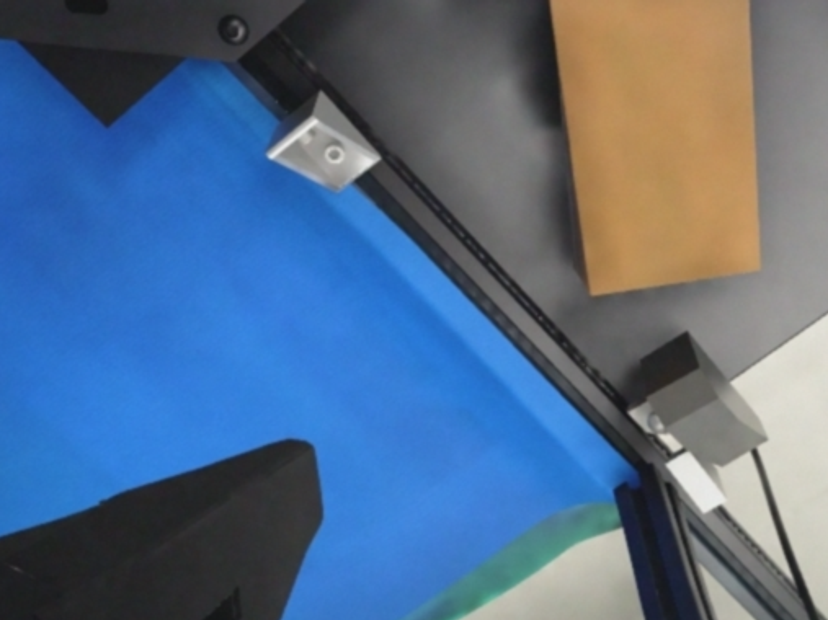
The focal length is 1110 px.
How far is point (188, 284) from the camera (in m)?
0.402
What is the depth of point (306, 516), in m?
0.135
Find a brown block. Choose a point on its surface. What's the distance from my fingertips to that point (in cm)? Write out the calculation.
Where the fingertips would meet: pixel (588, 504), depth ≈ 13.7 cm
Brown block: pixel (624, 79), depth ≈ 35.8 cm
Ahead = object depth - fingertip depth = 35.8 - 13.7 = 22.1 cm
Right of the fingertips ≈ 1.4 cm
Down from the fingertips ≈ -11.4 cm
Total distance = √(ahead² + right² + down²) = √(22.1² + 1.4² + (-11.4)²) = 24.9 cm
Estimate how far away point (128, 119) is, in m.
0.371
